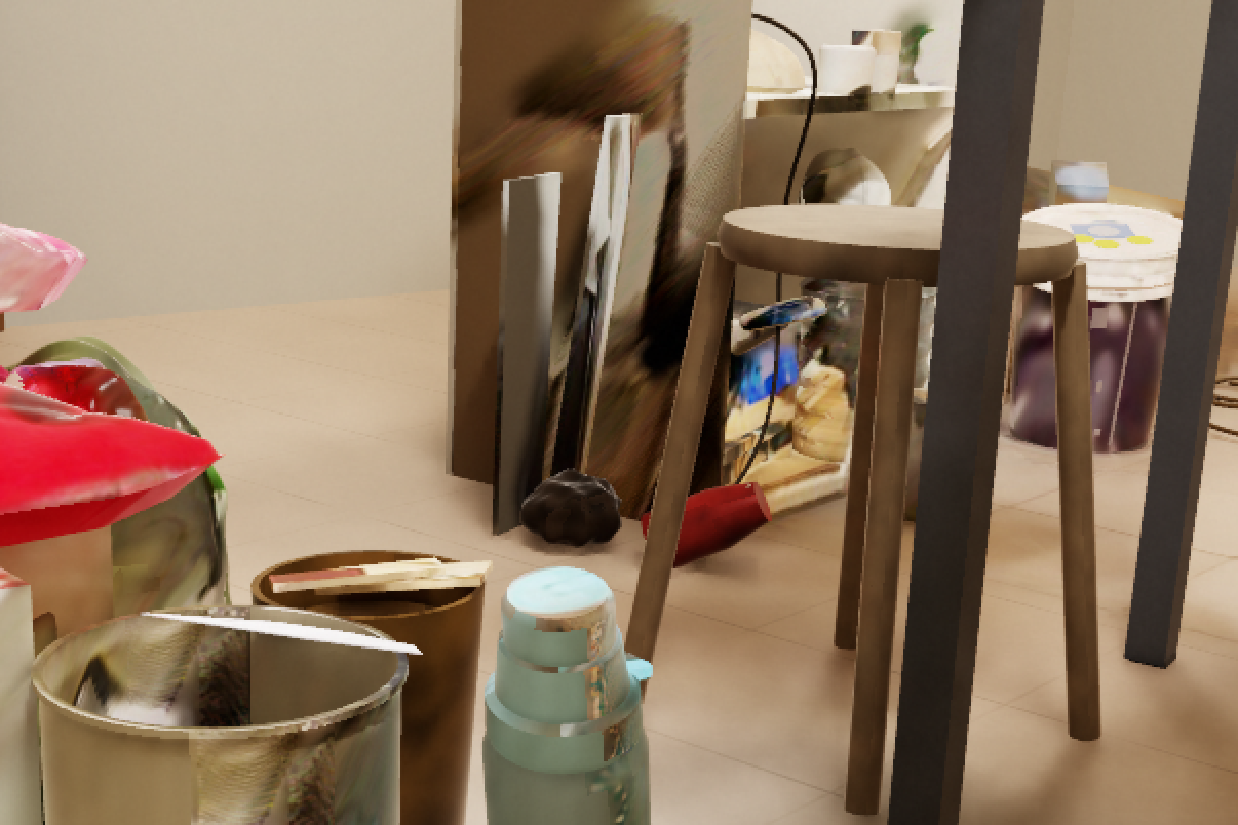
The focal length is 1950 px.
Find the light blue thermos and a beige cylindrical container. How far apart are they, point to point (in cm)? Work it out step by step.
Light blue thermos: at (586, 764), depth ~ 113.3 cm
Beige cylindrical container: at (257, 739), depth ~ 111.4 cm
Offset across the image ~ 18.9 cm
Depth offset = 113.3 - 111.4 = 1.9 cm
Total distance = sqrt(offset across the image**2 + depth offset**2) = sqrt(18.9**2 + 1.9**2) = 19.0 cm
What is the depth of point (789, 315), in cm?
245.2
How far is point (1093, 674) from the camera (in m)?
1.771
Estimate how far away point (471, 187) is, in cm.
250.5
